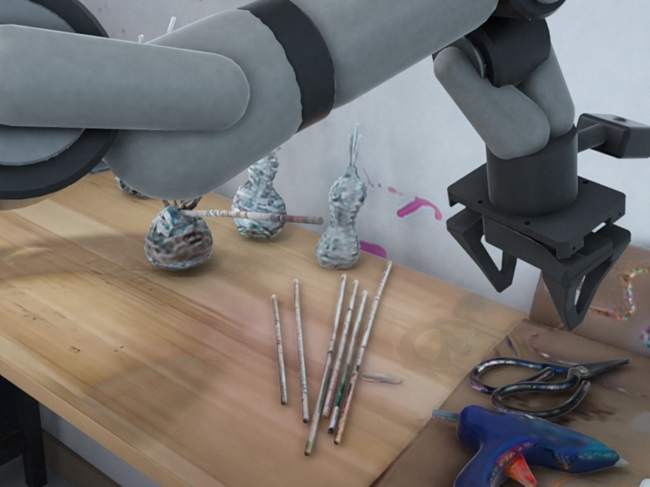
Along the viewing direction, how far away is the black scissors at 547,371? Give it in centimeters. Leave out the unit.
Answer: 69.3
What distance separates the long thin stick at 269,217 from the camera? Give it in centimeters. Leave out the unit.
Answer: 65.6
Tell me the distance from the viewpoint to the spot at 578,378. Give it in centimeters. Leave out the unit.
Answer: 68.1
